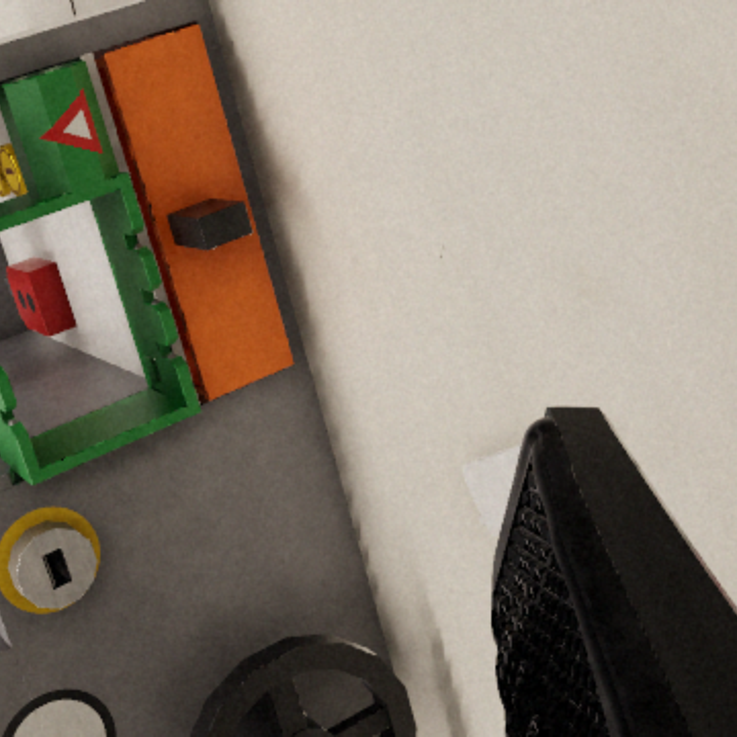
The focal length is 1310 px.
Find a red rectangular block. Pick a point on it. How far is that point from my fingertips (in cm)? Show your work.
Where the fingertips would meet: at (244, 494), depth: about 10.8 cm
Red rectangular block: at (54, 310), depth: about 49.1 cm
Forward = object depth - fingertip depth = 49.1 - 10.8 = 38.3 cm
Right of the fingertips: about -6.9 cm
Down from the fingertips: about -3.2 cm
Distance = sqrt(forward^2 + right^2 + down^2) = sqrt(38.3^2 + (-6.9)^2 + (-3.2)^2) = 39.0 cm
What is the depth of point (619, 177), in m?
0.27
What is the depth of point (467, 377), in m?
0.35
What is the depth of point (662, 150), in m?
0.26
